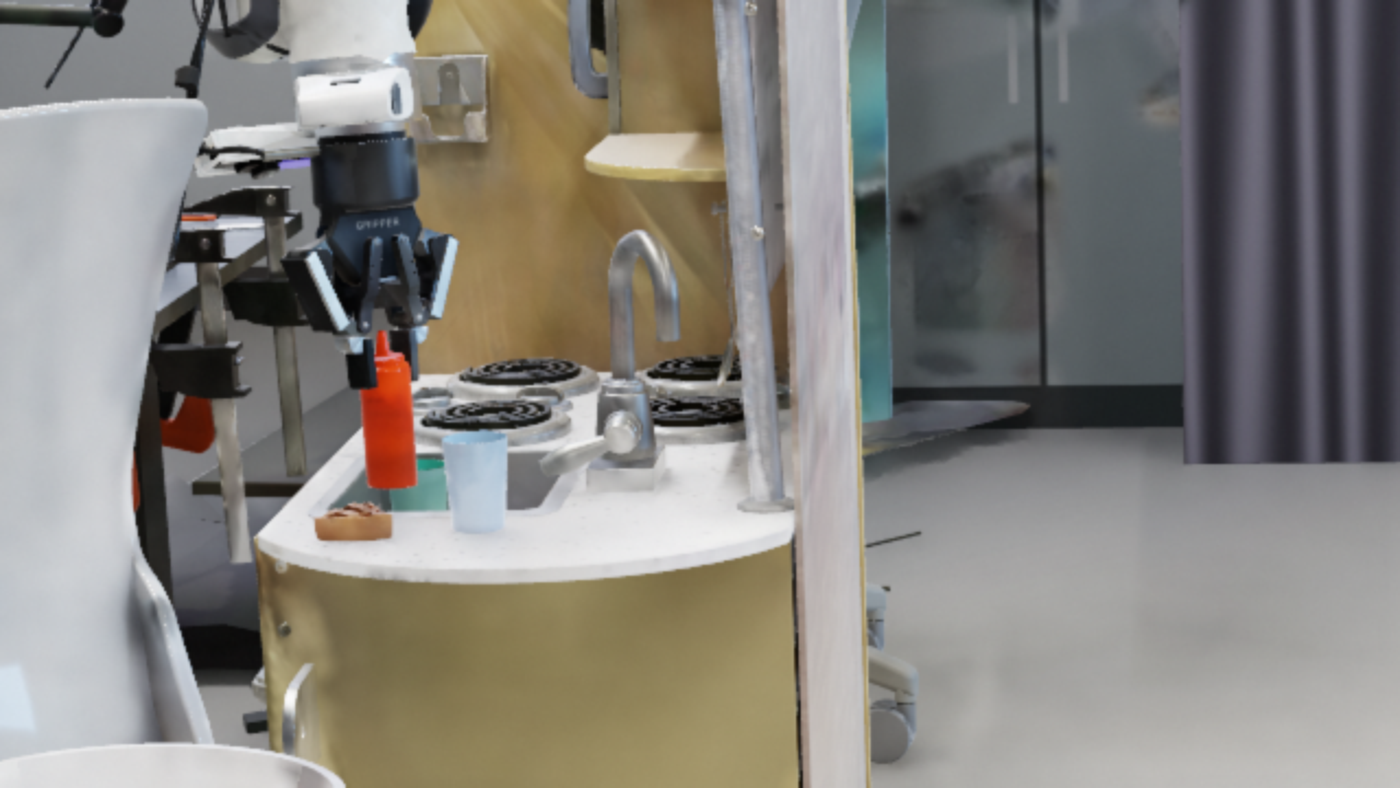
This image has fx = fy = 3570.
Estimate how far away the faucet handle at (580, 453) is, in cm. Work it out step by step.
True span ~ 7.9 cm
Edge pixels: (544, 472), (638, 425)
Span in pixels = sqrt((638 - 544)**2 + (472 - 425)**2) = 105 px
Depth = focal length * true span / span in pixels = 3570 * 7.9 / 105 = 268.6 cm
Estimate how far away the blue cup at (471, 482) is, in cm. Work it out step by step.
True span ~ 4.2 cm
Edge pixels: (446, 482), (505, 482)
Span in pixels = 505 - 446 = 59 px
Depth = focal length * true span / span in pixels = 3570 * 4.2 / 59 = 254.1 cm
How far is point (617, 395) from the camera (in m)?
2.69
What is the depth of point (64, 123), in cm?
207.5
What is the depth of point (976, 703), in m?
4.16
